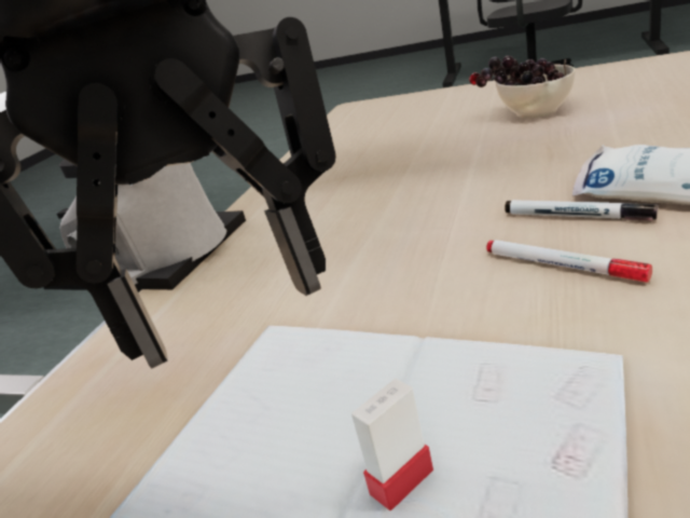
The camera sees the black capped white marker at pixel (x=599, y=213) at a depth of 22.2 inches.
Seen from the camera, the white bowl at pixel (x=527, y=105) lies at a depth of 33.9 inches.
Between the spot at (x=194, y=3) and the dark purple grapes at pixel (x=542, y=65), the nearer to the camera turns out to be the spot at (x=194, y=3).
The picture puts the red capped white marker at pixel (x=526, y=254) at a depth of 20.6 inches.
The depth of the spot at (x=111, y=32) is 7.8 inches.
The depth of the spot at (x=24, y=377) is 24.0 inches.
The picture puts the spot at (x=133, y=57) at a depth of 8.0 inches.
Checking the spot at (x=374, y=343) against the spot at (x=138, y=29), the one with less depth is the spot at (x=138, y=29).
